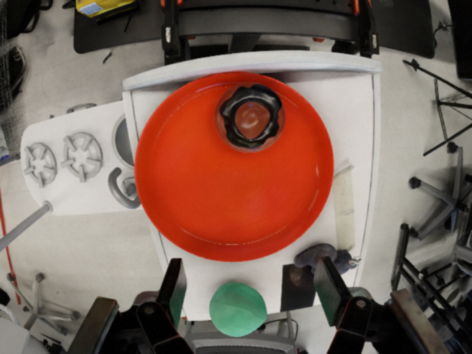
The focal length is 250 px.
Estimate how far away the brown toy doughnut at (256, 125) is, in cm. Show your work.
Physical span ≈ 5.8 cm
Edge pixels: (213, 117), (285, 117)
Span in pixels = 285 − 213 = 72 px
Distance from the camera = focal length × physical span / span in pixels = 250 × 5.8 / 72 = 20.1 cm
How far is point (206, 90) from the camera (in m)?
0.204
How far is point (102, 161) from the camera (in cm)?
58.6
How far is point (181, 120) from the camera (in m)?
0.212
